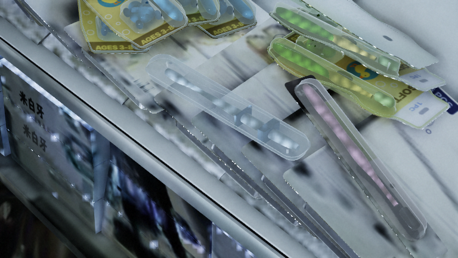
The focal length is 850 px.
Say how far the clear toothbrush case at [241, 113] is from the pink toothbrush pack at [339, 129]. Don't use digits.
Ten centimetres
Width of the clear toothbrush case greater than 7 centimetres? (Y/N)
N
